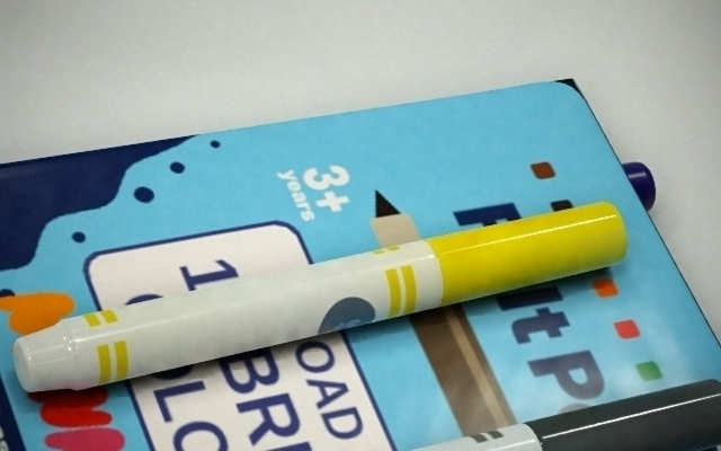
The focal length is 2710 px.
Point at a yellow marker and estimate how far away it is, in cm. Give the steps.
Position in the image: (306, 310)
Edges: (14, 367), (441, 272)
Size in the image = √((441 - 14)² + (367 - 272)²) = 437 px
Physical size ≈ 9.4 cm
Distance = focal length × physical size / size in the image = 2710 × 9.4 / 437 = 58.3 cm
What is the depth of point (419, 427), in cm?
56.8
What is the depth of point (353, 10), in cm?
66.7
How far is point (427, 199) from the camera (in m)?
0.610
